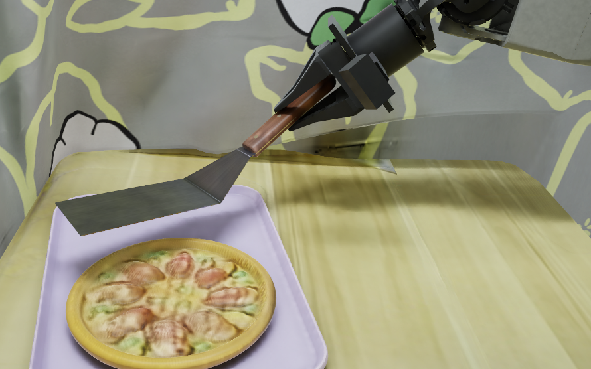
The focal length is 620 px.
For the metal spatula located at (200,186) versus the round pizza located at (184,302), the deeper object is the metal spatula.
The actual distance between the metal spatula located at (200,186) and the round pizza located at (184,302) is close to 13.4 cm.
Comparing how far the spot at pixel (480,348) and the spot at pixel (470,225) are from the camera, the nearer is the spot at pixel (480,348).
